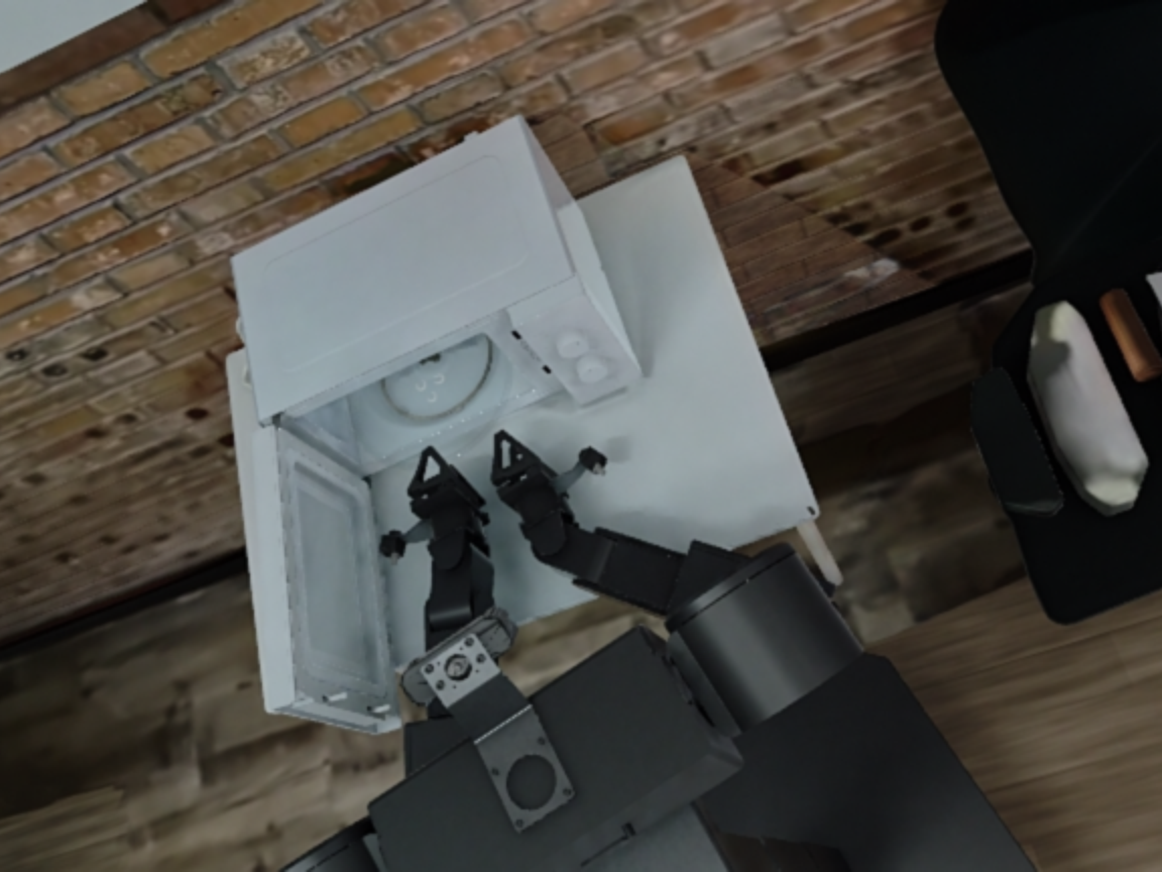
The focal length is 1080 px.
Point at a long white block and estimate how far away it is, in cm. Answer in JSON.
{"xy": [1104, 481], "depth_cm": 147.8}
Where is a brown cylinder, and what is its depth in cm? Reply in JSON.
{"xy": [1146, 370], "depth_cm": 152.5}
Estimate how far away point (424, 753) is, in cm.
122.8
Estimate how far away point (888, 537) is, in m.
2.06
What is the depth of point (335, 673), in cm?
129.9
